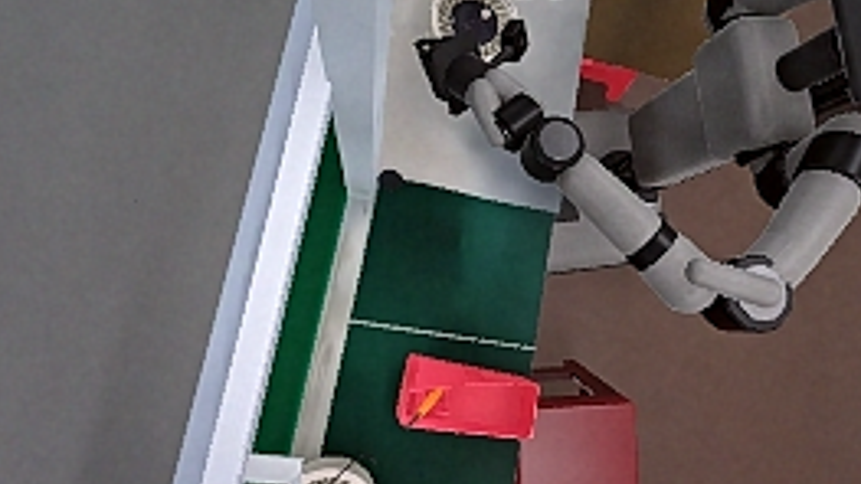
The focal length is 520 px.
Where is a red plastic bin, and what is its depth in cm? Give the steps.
Pixel: (489, 397)
Opposite edges: (462, 431), (476, 366)
Size in pixels = √((476 − 462)² + (431 − 366)²) = 66 px
True size ≈ 10.0 cm
Depth = focal length × true size ÷ size in pixels = 520 × 10.0 ÷ 66 = 78.8 cm
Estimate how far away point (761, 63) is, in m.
0.744
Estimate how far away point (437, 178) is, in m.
0.843
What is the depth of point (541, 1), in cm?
93.5
